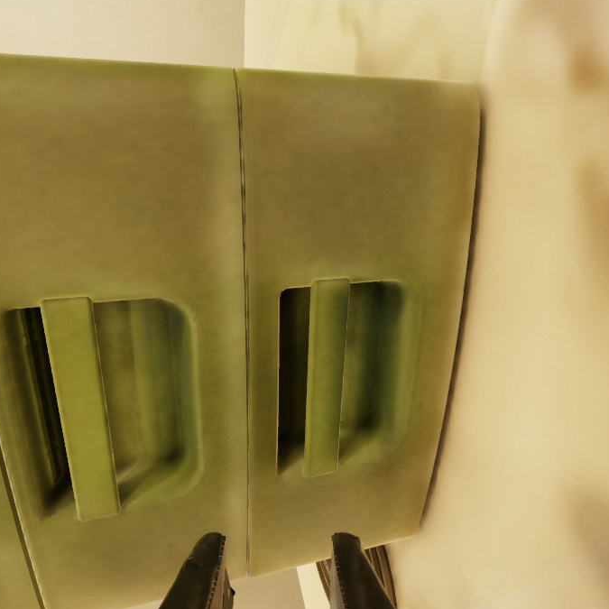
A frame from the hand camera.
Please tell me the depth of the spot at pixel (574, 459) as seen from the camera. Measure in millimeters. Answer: 109 millimeters.
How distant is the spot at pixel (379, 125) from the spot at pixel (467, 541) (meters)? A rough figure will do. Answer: 0.13 meters.
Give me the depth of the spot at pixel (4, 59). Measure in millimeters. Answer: 91 millimeters.
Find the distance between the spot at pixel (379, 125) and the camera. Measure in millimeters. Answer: 116 millimeters.
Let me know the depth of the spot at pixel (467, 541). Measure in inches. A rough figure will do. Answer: 6 inches.
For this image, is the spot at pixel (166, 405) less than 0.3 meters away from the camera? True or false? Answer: True.
